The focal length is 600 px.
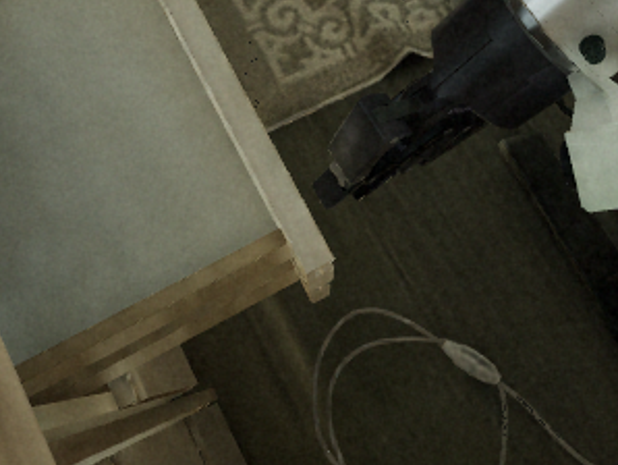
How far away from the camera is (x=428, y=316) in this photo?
0.976m

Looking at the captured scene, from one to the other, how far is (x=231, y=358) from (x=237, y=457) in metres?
0.155

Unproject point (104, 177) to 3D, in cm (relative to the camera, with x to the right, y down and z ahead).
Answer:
(-15.4, -4.2, 46.2)

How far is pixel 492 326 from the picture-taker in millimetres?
968

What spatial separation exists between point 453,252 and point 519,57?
724 millimetres

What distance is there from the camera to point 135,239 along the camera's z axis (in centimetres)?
45.2

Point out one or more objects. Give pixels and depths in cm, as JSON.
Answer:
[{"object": "white power cable", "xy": [471, 356], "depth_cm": 94.1}]

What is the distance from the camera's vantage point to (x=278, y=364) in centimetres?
97.3

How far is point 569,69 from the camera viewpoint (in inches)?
11.91

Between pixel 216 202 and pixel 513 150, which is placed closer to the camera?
pixel 216 202

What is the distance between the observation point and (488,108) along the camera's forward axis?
0.314 metres

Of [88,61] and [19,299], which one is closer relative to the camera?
[19,299]

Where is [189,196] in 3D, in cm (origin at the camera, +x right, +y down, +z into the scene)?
(-8.9, -2.8, 45.7)

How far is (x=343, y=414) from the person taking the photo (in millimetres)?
955

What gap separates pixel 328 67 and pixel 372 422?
0.598 metres

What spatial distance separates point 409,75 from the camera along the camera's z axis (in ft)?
3.461

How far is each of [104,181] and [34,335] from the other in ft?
0.394
